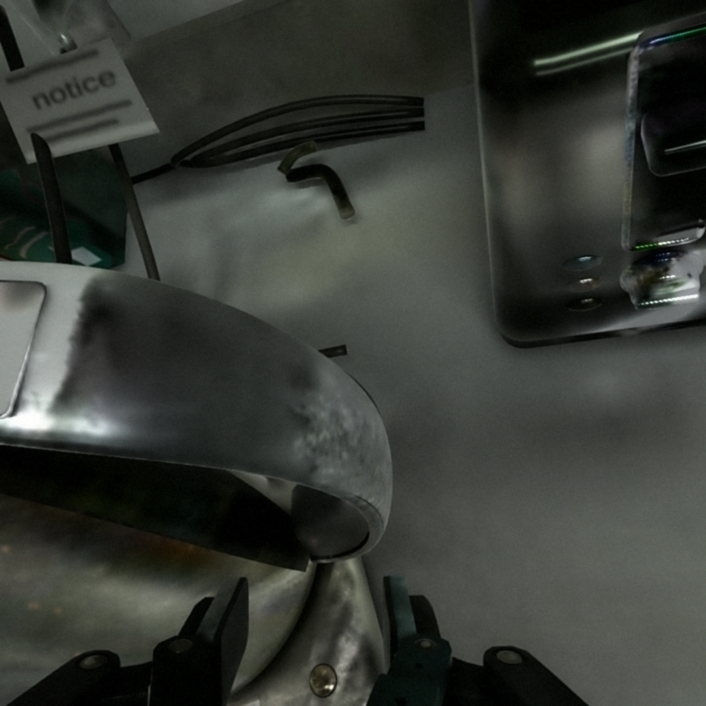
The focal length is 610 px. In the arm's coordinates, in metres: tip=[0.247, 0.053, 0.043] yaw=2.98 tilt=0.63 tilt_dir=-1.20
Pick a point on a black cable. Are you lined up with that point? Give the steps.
Black cable: at (54, 207)
Where the gripper would land if lowered straight down: (416, 622)
Error right in the image ≈ -0.156 m
Error up in the image ≈ 0.200 m
Image right, in the arm's axes = (cos(yaw), sin(yaw)) = (cos(2.98), sin(2.98)) = (-0.987, 0.161)
Image up, in the arm's axes = (-sin(yaw), cos(yaw)) = (-0.161, -0.987)
Move = error right · image right + error up · image up = -0.156 · (-0.987, 0.161) + 0.200 · (-0.161, -0.987) = (0.122, -0.223) m
New position = tip + move = (0.247, 0.053) + (0.122, -0.223) = (0.369, -0.170) m
Length of the move = √(0.122² + (-0.223)²) = 0.254 m
Lined up (within 0.02 m)? 0.254 ≥ 0.02, so no
